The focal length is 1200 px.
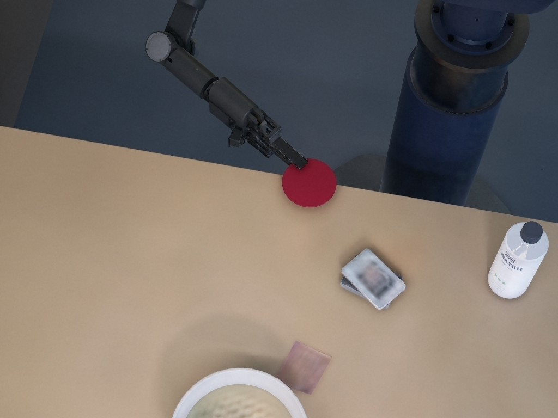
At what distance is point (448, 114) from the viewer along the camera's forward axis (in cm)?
205.1

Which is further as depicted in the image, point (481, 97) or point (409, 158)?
point (409, 158)

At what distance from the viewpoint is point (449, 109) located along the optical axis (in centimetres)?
204.8

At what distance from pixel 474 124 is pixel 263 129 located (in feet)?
1.203

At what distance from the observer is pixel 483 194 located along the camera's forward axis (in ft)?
9.283

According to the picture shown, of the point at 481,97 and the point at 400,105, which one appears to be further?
the point at 400,105

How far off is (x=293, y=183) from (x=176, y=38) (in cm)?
35.5

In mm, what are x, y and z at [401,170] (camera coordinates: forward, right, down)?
(2287, 233, -74)

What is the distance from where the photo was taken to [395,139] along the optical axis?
2.251 meters

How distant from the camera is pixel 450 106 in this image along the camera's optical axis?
6.698 feet

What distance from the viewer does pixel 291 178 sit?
202.0 centimetres

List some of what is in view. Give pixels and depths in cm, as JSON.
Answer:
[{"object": "red round coaster", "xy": [296, 187], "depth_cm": 201.3}, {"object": "flat pink rectangle", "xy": [308, 367], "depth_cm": 188.8}, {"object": "flat whitish box", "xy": [386, 288], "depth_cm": 192.7}, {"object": "white water bottle", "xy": [501, 277], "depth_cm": 189.5}]

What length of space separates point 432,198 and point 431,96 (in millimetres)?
327

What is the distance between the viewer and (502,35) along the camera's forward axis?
1.928 m

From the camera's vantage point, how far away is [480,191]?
283.2cm

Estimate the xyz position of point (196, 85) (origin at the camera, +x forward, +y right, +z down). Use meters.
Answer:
(2.081, -0.142, -0.215)

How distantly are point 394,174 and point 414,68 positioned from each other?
324 millimetres

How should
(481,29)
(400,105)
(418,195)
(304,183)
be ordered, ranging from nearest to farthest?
(481,29) < (304,183) < (400,105) < (418,195)
